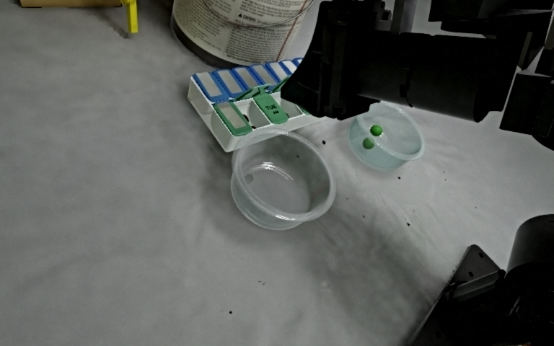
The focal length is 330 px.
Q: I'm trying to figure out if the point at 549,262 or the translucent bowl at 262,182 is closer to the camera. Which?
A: the point at 549,262
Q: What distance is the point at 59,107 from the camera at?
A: 304 mm
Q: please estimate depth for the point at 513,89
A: 196 mm
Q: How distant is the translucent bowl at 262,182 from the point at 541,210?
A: 489 mm
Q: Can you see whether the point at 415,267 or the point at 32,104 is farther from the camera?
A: the point at 415,267
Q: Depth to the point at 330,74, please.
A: 299 mm
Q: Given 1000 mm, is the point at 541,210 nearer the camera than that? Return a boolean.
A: true
